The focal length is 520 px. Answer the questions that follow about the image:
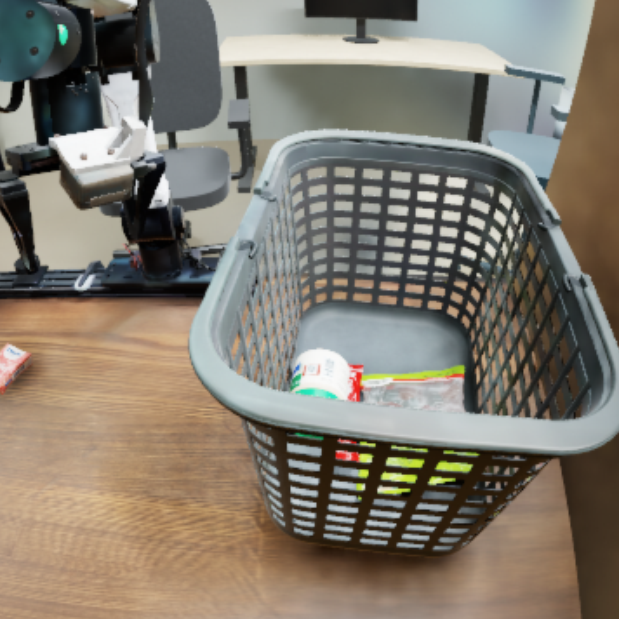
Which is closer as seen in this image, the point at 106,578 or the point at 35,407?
the point at 106,578

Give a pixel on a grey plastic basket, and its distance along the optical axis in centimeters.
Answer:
(367, 339), 69.8 centimeters

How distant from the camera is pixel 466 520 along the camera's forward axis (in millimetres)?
491

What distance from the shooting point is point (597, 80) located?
0.568m

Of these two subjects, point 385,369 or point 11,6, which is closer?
point 11,6

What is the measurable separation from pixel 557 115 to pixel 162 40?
137.1 cm

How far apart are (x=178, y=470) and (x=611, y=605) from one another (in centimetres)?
49.0

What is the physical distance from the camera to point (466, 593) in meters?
0.452

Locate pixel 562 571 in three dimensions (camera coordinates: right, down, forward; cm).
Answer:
(28.4, 27.0, 46.6)

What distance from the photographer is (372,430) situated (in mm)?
270

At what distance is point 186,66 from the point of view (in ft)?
5.805

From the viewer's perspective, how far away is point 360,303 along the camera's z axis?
2.384 feet

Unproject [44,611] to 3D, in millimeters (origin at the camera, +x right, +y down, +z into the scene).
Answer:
(-260, 305, 409)

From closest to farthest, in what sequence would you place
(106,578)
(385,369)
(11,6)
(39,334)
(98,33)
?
(11,6)
(106,578)
(98,33)
(385,369)
(39,334)

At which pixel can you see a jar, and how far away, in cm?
(317,367), 56.5 cm

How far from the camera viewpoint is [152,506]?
0.519 m

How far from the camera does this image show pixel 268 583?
1.506ft

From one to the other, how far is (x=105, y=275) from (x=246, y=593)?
551 mm

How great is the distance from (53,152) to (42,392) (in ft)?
1.385
